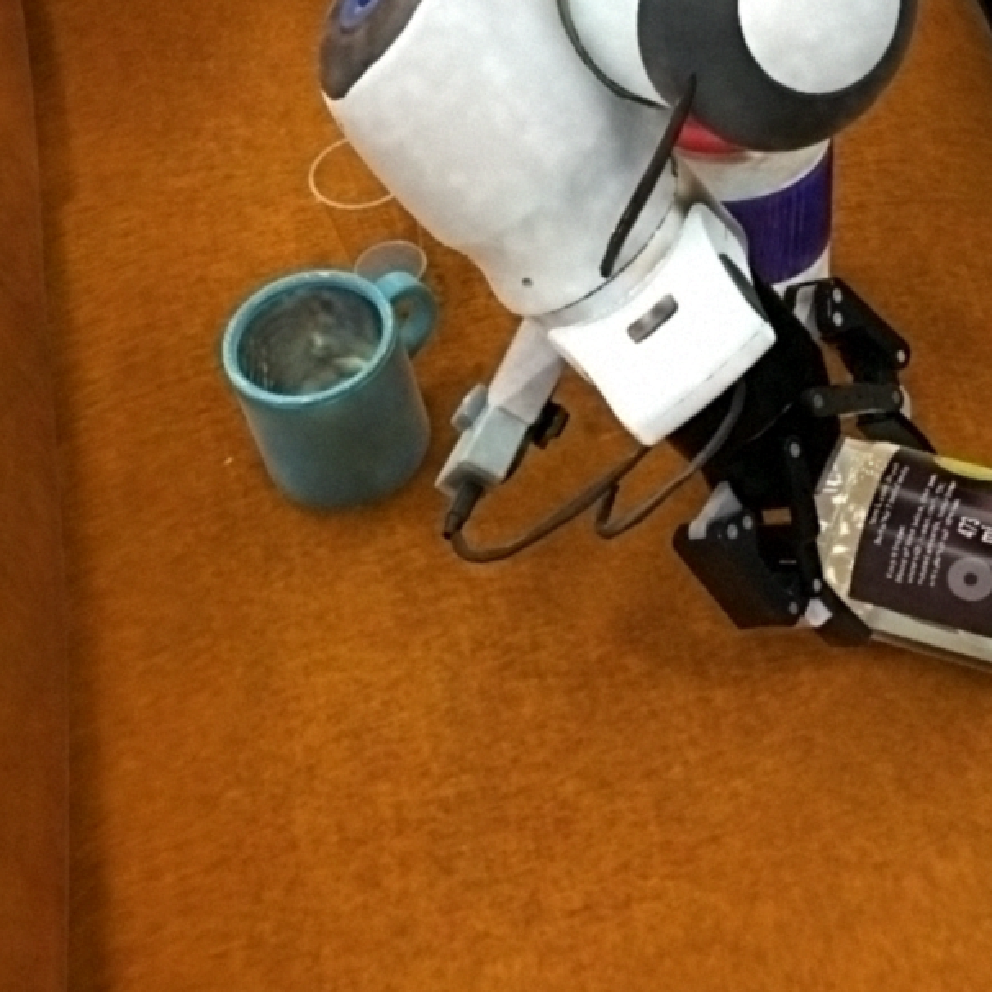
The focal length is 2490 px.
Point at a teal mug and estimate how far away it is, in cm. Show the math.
Location: (338, 342)
Opposite edges: (326, 508), (332, 270)
Size in the image = √((332 - 326)² + (508 - 270)²) = 238 px
Real size ≈ 11.3 cm
Distance from the camera = focal length × real size / size in the image = 2490 × 11.3 / 238 = 118.2 cm
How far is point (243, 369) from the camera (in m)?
1.16
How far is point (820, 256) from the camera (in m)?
1.17
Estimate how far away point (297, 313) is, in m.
1.18
